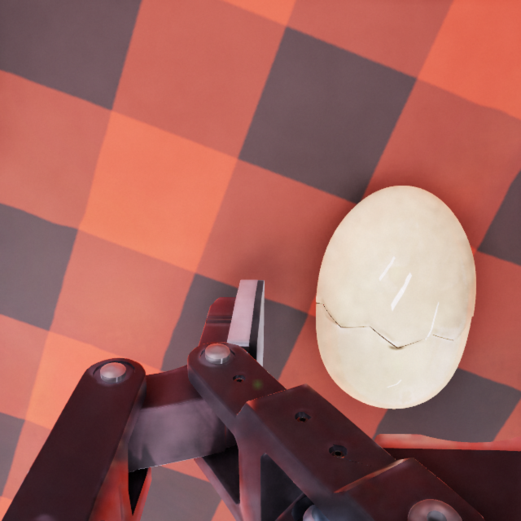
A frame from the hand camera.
Would the gripper still be short of the spot at pixel 242,253 after advancing 5 cm in the direction it points?
=> nope
What distance is the spot at pixel 490,426 from the camera at in centimetres? Leave out the unit.
=> 21
Along the gripper's pointing direction, would the spot at pixel 325,15 lie beyond a 5 cm advance?
=> nope
camera image wise should i go up or down to be aiming at the spot at pixel 325,15
=> up
If I wanted my jaws lined up with the spot at pixel 490,426, how far would I slide sideways in centimetres?
=> right: 4
To aim at the spot at pixel 242,253, where should the TCP go, across and up or down in centimetres?
=> left: 5, up: 1
By how much, and which way, is the spot at pixel 325,15 off to the side of the gripper in centimetres?
=> left: 2
